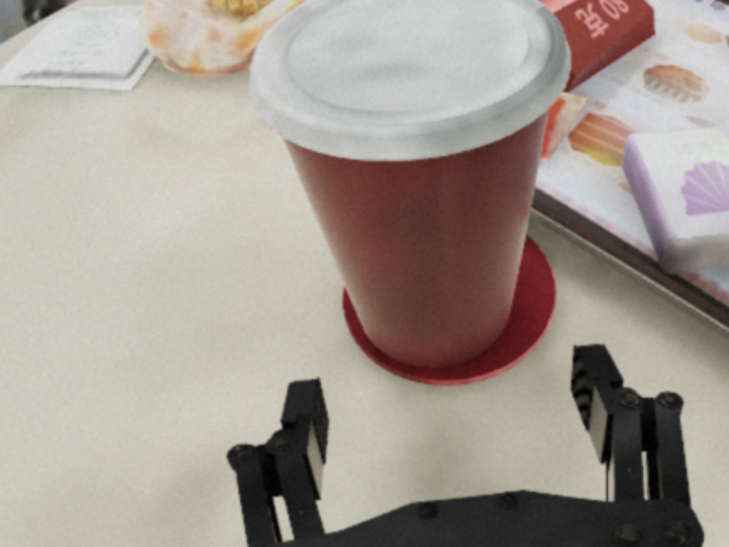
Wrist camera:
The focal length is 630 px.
Is point x=618, y=44 in front of the white paper located at x=108, y=44, as seen from the camera? Yep.
Point x=346, y=187 — depth? Use millimetres. Looks like 162 millimeters.
how far away is point x=684, y=125 from the white paper located at x=108, y=44
Use millimetres. It comes to 427 millimeters.
